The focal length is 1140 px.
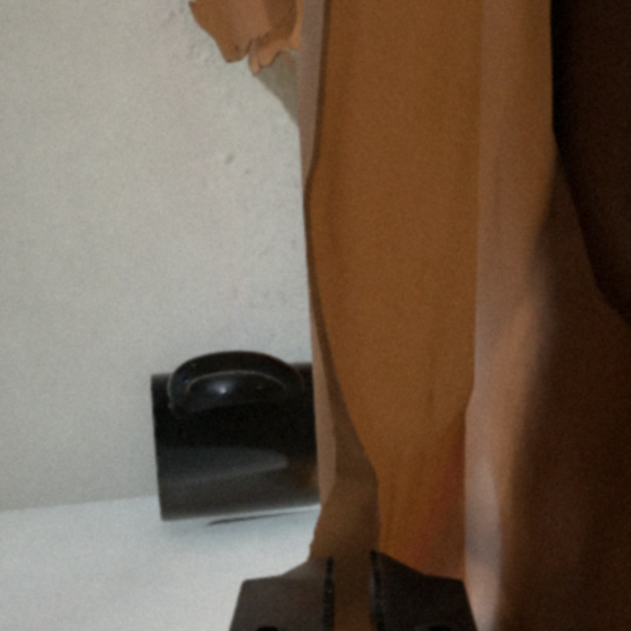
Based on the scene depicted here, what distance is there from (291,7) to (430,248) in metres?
0.274

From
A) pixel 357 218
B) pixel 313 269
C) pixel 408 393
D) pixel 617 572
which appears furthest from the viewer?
pixel 408 393

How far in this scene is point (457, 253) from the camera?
342 mm

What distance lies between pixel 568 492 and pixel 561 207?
71 millimetres

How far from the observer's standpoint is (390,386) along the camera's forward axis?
31.6cm

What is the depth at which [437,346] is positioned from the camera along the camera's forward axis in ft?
1.116

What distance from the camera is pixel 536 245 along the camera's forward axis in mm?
299

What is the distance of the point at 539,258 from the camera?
297mm

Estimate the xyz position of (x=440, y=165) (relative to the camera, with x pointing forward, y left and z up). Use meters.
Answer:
(0.322, -0.035, 0.043)

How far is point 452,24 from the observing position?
0.314 metres

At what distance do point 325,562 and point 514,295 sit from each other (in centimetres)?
15.1

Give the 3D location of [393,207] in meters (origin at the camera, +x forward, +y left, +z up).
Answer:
(0.301, -0.021, 0.028)

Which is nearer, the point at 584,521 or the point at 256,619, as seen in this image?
the point at 256,619

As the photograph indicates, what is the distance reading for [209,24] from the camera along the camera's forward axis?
0.655m

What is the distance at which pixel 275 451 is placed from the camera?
629 mm

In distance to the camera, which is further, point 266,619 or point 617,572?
point 617,572

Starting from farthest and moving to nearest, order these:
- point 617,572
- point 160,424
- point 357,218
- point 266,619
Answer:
point 160,424 → point 357,218 → point 617,572 → point 266,619

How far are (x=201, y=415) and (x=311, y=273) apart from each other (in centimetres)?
44.5

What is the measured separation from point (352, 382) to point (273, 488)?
0.351 meters

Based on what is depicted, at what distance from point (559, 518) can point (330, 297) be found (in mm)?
83

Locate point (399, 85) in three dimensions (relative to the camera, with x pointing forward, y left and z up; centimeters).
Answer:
(29.3, -2.2, 5.9)

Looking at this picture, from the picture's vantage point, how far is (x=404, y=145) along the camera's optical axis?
0.987ft

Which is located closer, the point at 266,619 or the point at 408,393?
the point at 266,619
